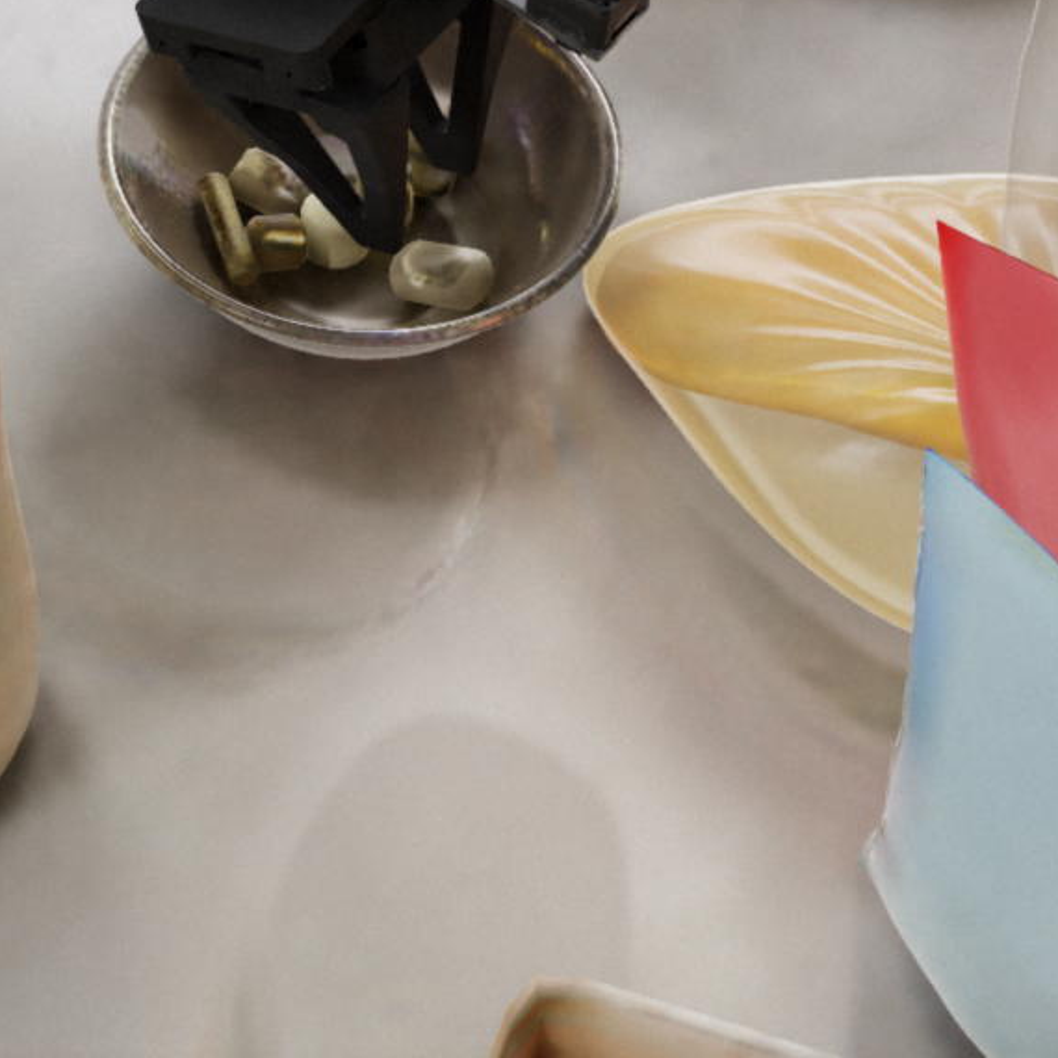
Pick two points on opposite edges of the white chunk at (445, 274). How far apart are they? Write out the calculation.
Actual span: about 3.0 cm
Edge pixels: (389, 265), (493, 283)
Span in the image = sqrt((493 - 389)^2 + (283 - 265)^2) = 106 px
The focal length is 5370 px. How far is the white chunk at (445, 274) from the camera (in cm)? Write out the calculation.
Distance = focal length * actual span / span in the image = 5370 * 3.0 / 106 = 152.0 cm
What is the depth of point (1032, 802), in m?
1.26
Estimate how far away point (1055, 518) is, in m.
1.34
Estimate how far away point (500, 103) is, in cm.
156.8
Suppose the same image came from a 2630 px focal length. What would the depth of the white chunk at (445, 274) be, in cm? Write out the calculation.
Distance = focal length * actual span / span in the image = 2630 * 3.0 / 106 = 74.4 cm
